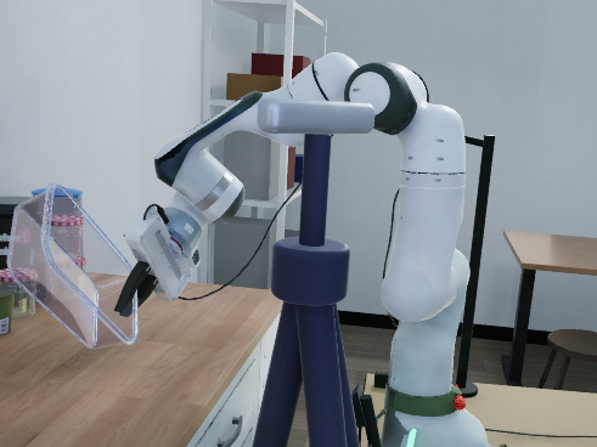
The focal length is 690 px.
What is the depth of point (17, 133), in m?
1.663
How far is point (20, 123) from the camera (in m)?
1.669
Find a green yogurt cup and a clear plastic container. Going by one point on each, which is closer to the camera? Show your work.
Green yogurt cup: pixel (0, 309), depth ~ 136.4 cm
Clear plastic container: pixel (71, 290), depth ~ 105.5 cm
Comparison: 105.5 < 136.4
Closer to the camera: clear plastic container
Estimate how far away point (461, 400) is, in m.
1.220
